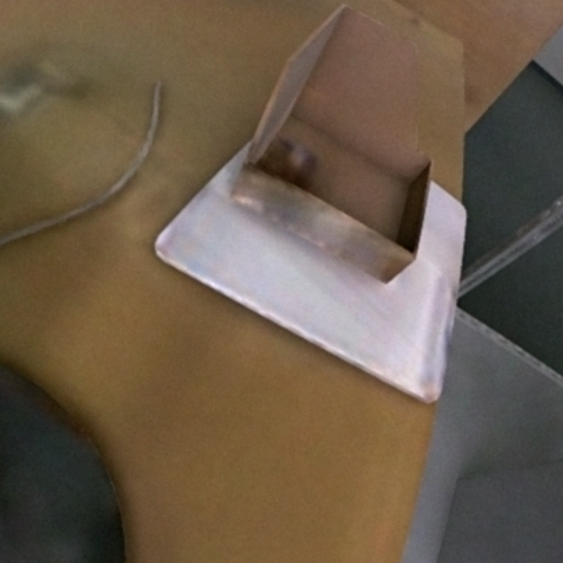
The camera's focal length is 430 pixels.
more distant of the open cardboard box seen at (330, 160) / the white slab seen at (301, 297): The open cardboard box.
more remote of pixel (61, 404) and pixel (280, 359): Pixel (280, 359).
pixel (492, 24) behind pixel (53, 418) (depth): 476 mm.
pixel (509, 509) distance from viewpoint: 724 mm.
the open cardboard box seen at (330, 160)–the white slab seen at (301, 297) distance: 148 mm.
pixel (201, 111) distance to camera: 370 mm.
